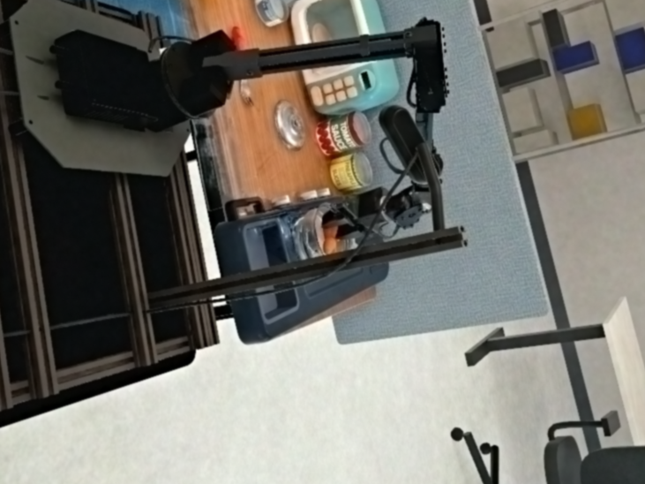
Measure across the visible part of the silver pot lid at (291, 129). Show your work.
True span ≈ 9.4 cm
Opposite edges: (281, 99), (298, 150)
Apparent span = √((298 - 281)² + (150 - 99)²) = 54 px
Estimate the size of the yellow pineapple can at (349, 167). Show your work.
True span ≈ 6.5 cm
Opposite edges: (346, 155), (355, 188)
Apparent span = √((355 - 346)² + (188 - 155)²) = 34 px
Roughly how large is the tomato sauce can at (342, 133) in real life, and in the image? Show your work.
True span ≈ 10.6 cm
Opposite edges: (317, 142), (369, 124)
Apparent span = √((369 - 317)² + (142 - 124)²) = 55 px
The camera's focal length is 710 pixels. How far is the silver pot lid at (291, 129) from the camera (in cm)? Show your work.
Depth = focal length × true span / apparent span = 710 × 9.4 / 54 = 123.6 cm
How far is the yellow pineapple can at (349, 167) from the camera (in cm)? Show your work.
Depth = focal length × true span / apparent span = 710 × 6.5 / 34 = 135.7 cm
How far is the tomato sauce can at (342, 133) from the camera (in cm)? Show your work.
Depth = focal length × true span / apparent span = 710 × 10.6 / 55 = 136.8 cm
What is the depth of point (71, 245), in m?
0.821
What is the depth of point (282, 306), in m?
1.073
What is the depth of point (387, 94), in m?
1.320
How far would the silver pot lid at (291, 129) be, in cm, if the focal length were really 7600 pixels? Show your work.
Depth = focal length × true span / apparent span = 7600 × 9.4 / 54 = 1323.0 cm
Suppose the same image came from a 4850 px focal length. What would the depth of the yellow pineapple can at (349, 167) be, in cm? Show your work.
Depth = focal length × true span / apparent span = 4850 × 6.5 / 34 = 927.2 cm
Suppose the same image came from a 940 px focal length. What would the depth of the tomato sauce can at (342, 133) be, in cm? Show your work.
Depth = focal length × true span / apparent span = 940 × 10.6 / 55 = 181.2 cm
